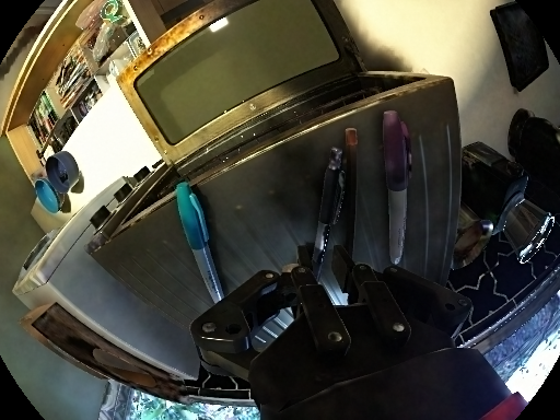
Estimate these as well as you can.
The light blue bowl at x=45, y=197 is how far from the camera (inches)?

around 15.0 inches

Camera distance of the dark blue bowl at x=62, y=156 (inches)?

around 12.7 inches

the pencil at x=351, y=141 vs the pen at x=329, y=207, which is further away

the pen

